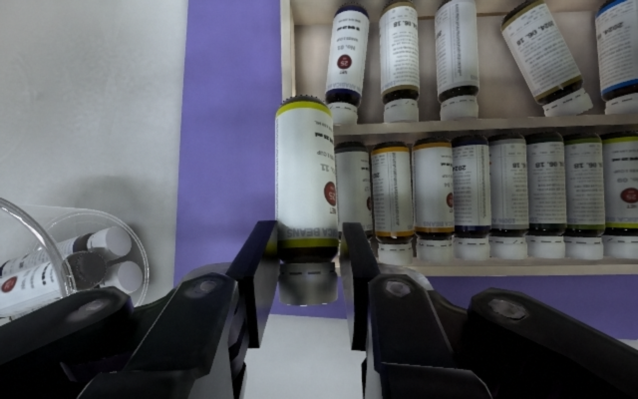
The camera sees the spot at pixel (174,74) at a depth of 0.194m.
The Euclidean distance from the spot at pixel (67,72) to the white bottle near (294,133) measures 0.220m.
The range from the camera to the spot at pixel (31,79) is 0.198m.
The estimated depth of the white bottle near (294,133) from the camera is 0.097m.
The spot at pixel (196,80) and the spot at pixel (326,395) are 0.247m apart.
